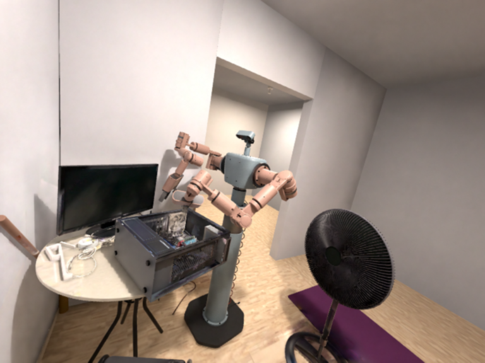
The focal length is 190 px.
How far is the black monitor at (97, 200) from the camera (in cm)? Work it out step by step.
Physical span ~ 56.1 cm
Edges: (57, 200), (153, 200)
Span in pixels = 153 - 57 = 96 px
Depth = focal length * physical span / span in pixels = 190 * 56.1 / 96 = 111.0 cm
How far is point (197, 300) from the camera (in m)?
1.672
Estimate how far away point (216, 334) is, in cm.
140.2
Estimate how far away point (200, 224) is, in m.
1.198
